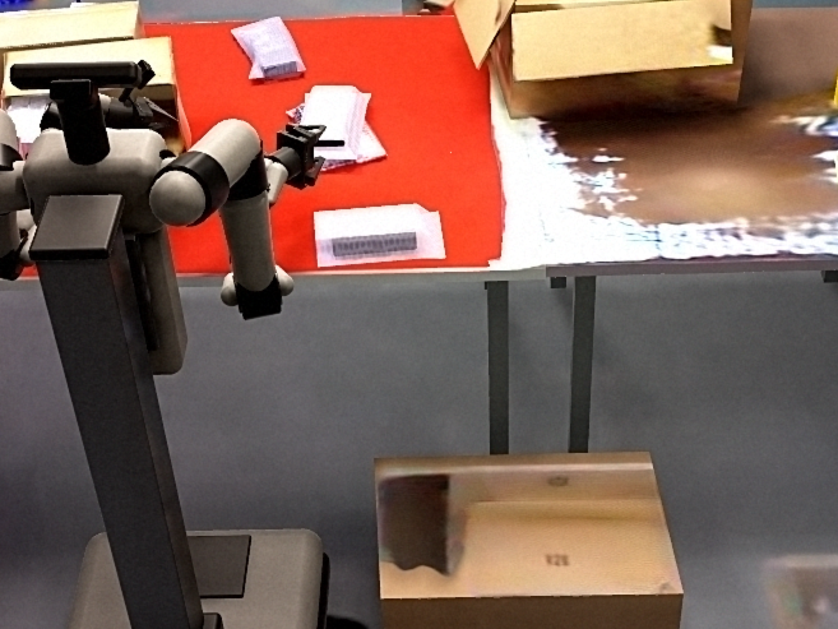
the brown carton located at [512, 613] to the translucent bubble wrap bag located at [350, 230] straight line - 0.77 m
real length of the translucent bubble wrap bag located at [350, 230] - 0.24 m
range to the translucent bubble wrap bag located at [350, 230] - 2.70 m
the brown carton located at [512, 613] distance from lens - 2.72 m
